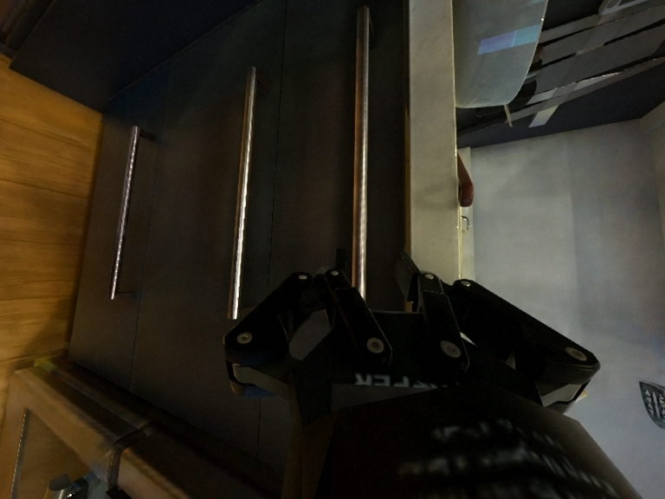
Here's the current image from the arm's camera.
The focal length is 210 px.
claw alignment to the drawer at column 218, row 164 = left 8.7 inches / up 2.5 inches
Vertical TCP aim correction toward the surface at column 203, row 320 (wrist cam) = down
hand-cam up/down offset from the tool axis to the surface at column 337, row 4 = up 10.1 inches
gap fingertips the surface at column 400, row 224 = 2.5 inches
